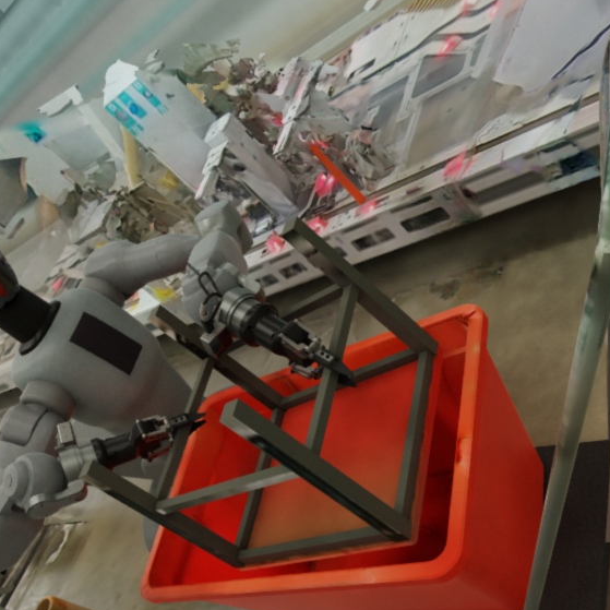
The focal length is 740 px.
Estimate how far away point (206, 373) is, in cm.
135.1
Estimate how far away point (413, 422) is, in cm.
111.5
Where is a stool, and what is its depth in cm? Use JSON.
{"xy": [346, 458], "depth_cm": 122.0}
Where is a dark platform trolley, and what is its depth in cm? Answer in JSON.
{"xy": [557, 582], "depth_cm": 121.8}
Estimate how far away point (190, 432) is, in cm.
130.4
